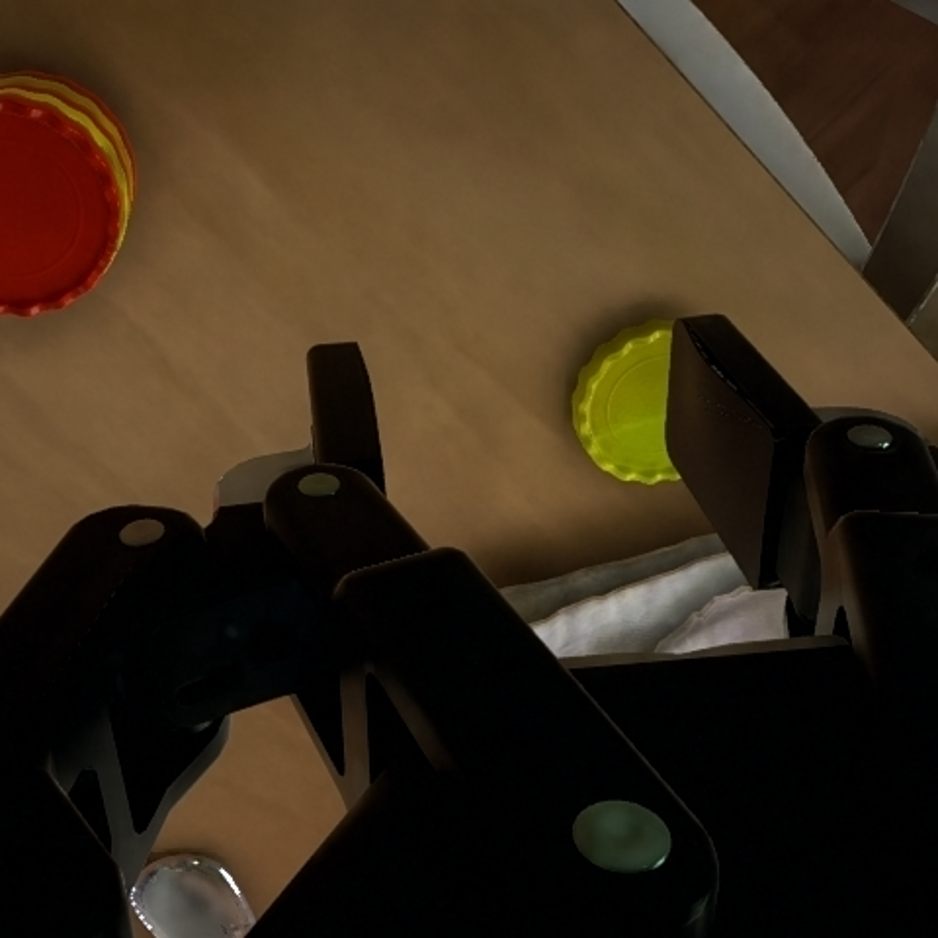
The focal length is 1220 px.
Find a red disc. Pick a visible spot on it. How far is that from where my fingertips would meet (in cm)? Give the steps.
Where the fingertips would meet: at (511, 386), depth: about 17.4 cm
Red disc: at (45, 235), depth: about 18.1 cm
Ahead = object depth - fingertip depth = 18.1 - 17.4 = 0.7 cm
Right of the fingertips: about -6.8 cm
Down from the fingertips: about -2.3 cm
Straight-line distance = sqrt(ahead^2 + right^2 + down^2) = sqrt(0.7^2 + (-6.8)^2 + (-2.3)^2) = 7.2 cm
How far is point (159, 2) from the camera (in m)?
0.193
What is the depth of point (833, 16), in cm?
94.1
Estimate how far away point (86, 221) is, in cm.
18.1
